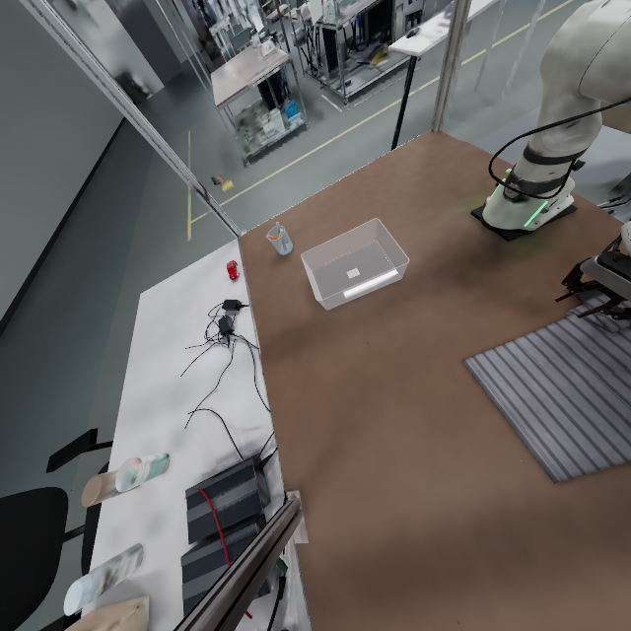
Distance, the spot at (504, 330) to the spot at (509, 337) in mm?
21 mm

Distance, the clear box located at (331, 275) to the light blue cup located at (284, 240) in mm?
282 mm

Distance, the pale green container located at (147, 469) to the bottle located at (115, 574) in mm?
232 mm

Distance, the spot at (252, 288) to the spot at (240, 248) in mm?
316 mm

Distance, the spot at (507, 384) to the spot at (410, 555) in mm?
450 mm

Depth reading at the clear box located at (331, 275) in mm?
758 mm

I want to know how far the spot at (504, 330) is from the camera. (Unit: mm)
507 mm

